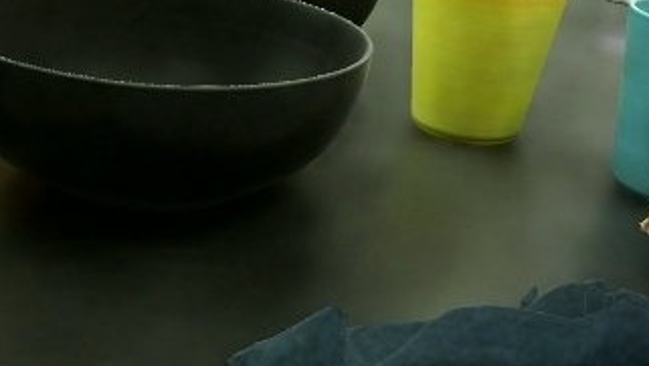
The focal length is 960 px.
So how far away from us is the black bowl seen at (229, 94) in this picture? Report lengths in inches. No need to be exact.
12
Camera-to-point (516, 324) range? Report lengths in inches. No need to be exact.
11
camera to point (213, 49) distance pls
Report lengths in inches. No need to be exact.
18
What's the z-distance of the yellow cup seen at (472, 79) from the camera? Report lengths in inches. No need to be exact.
19
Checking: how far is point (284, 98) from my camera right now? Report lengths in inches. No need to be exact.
13
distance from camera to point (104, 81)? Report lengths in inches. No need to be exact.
12
